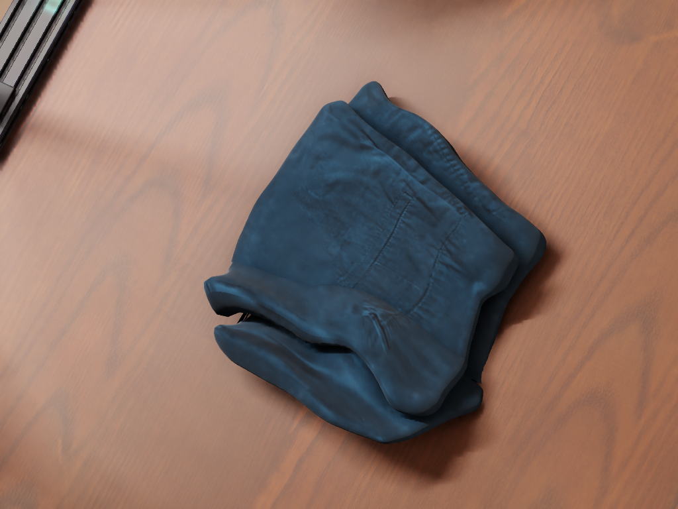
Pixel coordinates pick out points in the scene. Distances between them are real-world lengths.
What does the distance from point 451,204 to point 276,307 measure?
0.607ft

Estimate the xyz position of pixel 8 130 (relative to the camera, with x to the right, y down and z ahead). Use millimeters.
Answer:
(-325, -122, 1918)

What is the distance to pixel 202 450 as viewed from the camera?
5.974 ft

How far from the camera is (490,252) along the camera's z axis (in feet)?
5.777

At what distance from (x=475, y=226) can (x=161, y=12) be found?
40.6 cm

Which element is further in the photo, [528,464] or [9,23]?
[9,23]

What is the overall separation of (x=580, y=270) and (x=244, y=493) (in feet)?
1.229

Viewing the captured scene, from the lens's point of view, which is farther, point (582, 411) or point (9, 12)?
point (9, 12)

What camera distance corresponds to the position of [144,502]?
5.958ft

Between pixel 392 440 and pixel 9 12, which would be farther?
pixel 9 12

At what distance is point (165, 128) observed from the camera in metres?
1.904

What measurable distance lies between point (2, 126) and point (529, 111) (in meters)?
0.513

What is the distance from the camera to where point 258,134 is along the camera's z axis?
189.0 centimetres

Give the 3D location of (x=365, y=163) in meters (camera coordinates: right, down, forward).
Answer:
(0.024, -0.085, 1.811)

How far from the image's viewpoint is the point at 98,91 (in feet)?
6.308

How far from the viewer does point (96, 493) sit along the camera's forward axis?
182.4 cm

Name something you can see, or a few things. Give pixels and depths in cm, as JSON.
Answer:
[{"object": "dark blue folded garment", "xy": [376, 265], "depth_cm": 179.1}]

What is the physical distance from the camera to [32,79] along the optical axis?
75.40 inches
